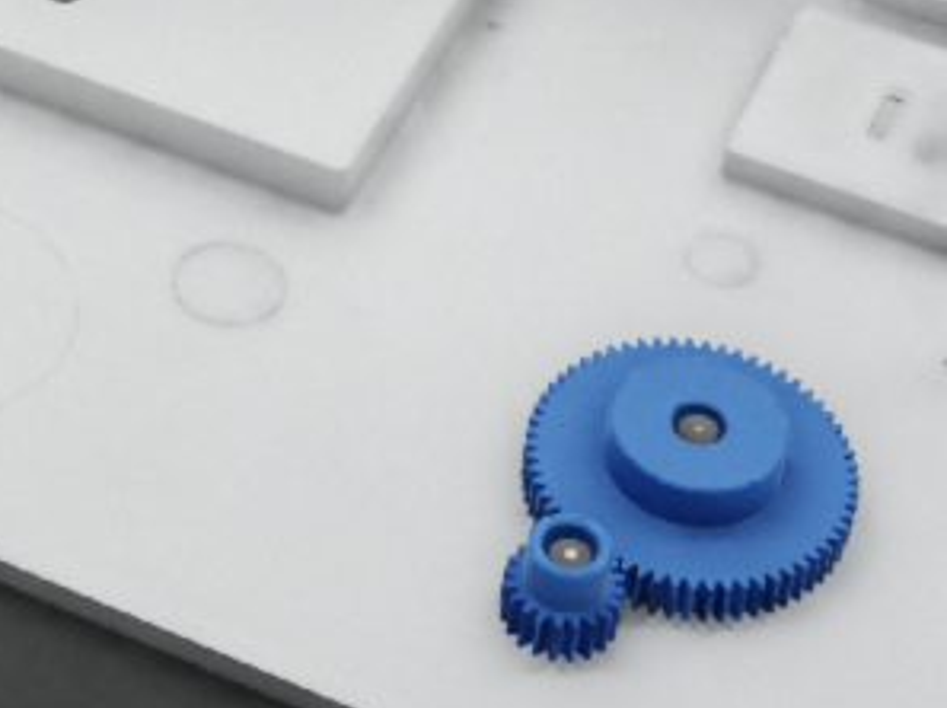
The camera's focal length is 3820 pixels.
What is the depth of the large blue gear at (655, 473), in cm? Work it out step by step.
True span ≈ 6.2 cm
Endpoints: (523, 450), (854, 510)
Span in pixels = sqrt((854 - 523)^2 + (510 - 450)^2) = 336 px
Depth = focal length * true span / span in pixels = 3820 * 6.2 / 336 = 70.5 cm
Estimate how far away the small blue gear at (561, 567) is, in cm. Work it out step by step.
True span ≈ 2.6 cm
Endpoints: (561, 514), (561, 653)
Span in pixels = 653 - 514 = 139 px
Depth = focal length * true span / span in pixels = 3820 * 2.6 / 139 = 71.5 cm
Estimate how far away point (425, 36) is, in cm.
80.7
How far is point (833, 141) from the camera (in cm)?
79.0
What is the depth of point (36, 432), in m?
0.744
